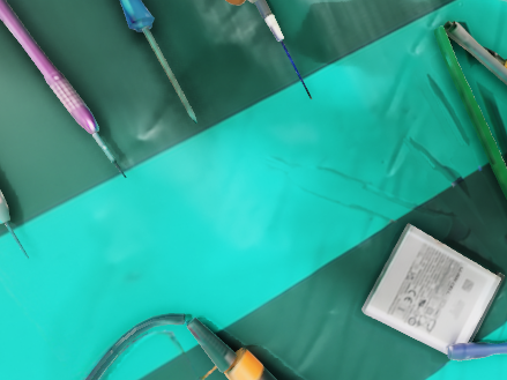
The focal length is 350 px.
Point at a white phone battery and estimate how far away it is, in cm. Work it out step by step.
Pixel: (459, 303)
Endpoints: (411, 337), (454, 250)
Size in pixels = √((454 − 411)² + (337 − 250)²) = 97 px
Physical size ≈ 5.2 cm
Depth = focal length × physical size / size in pixels = 350 × 5.2 / 97 = 18.8 cm
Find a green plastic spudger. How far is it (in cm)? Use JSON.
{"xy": [446, 53], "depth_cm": 18.9}
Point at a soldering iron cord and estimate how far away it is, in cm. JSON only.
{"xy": [106, 357], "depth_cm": 16.2}
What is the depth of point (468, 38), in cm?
18.7
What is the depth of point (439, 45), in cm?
19.0
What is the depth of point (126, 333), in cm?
16.5
